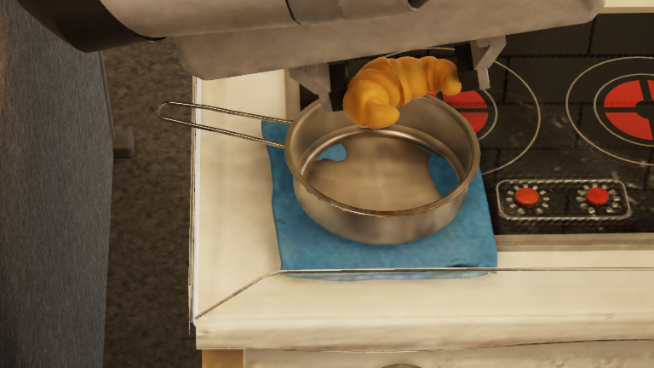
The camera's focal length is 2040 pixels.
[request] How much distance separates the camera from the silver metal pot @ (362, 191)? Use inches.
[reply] ~41.1 inches.
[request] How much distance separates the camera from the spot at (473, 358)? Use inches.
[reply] ~40.5 inches.
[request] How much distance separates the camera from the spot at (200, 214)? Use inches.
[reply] ~41.1 inches.
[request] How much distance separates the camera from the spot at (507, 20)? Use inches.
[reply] ~37.2 inches.
